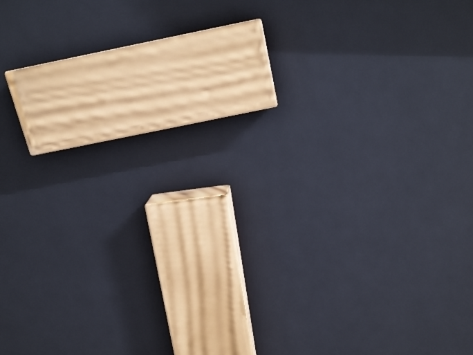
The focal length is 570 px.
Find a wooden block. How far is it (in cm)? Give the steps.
Location: (200, 248)
Edges: (163, 302), (246, 290)
Span in the image = √((246 − 163)² + (302 − 290)²) = 84 px
Actual span ≈ 2.3 cm
Depth = focal length × actual span / span in the image = 570 × 2.3 / 84 = 15.6 cm
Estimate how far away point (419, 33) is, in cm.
14.7
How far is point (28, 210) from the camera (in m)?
0.160
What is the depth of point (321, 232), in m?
0.162
